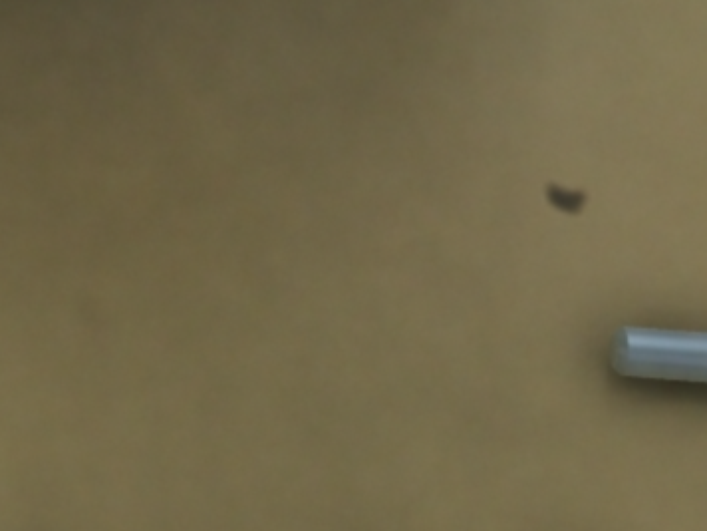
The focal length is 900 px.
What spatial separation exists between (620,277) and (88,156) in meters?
0.081

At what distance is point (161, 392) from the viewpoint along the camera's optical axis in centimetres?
12.9

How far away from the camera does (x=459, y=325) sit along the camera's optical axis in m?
0.133

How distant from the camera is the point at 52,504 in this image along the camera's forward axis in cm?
12.4

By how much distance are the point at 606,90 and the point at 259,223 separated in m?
0.057

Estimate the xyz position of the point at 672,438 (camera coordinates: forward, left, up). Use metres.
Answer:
(0.130, -0.041, -0.022)

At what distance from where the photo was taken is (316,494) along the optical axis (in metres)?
0.126

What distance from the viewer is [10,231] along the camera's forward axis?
0.134 m

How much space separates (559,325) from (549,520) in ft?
0.084

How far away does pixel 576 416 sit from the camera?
13.0cm

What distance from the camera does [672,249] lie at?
13.7 cm

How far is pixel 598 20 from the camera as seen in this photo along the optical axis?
0.146 meters

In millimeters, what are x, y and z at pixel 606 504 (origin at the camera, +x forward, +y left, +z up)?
(127, -32, -30)

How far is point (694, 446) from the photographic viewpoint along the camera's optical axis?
0.130 m

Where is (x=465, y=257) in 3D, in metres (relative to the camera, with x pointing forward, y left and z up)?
(0.135, -0.016, 0.002)
